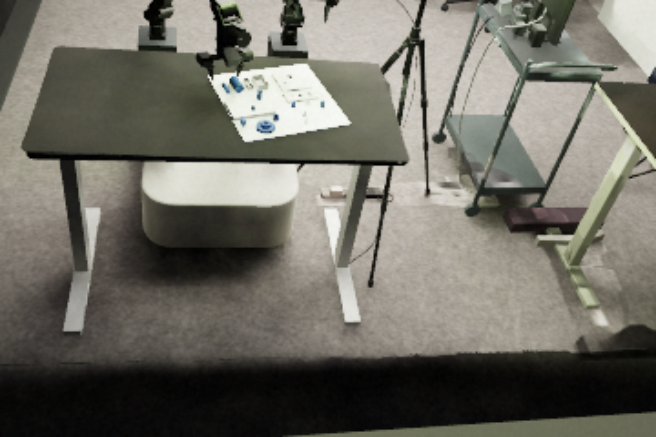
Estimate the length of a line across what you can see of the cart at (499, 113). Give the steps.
Real span ≈ 67.0 cm
Endpoints: (452, 88), (566, 149)
Apparent span = sqrt((566 - 452)^2 + (149 - 88)^2) = 129 px
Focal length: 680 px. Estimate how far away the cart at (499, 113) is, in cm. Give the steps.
Distance = focal length * real span / apparent span = 680 * 67.0 / 129 = 353.2 cm
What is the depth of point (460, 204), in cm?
341.9
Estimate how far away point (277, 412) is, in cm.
241.4
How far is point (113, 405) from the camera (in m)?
2.34
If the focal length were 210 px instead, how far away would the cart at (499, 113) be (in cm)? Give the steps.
Distance = focal length * real span / apparent span = 210 * 67.0 / 129 = 109.1 cm
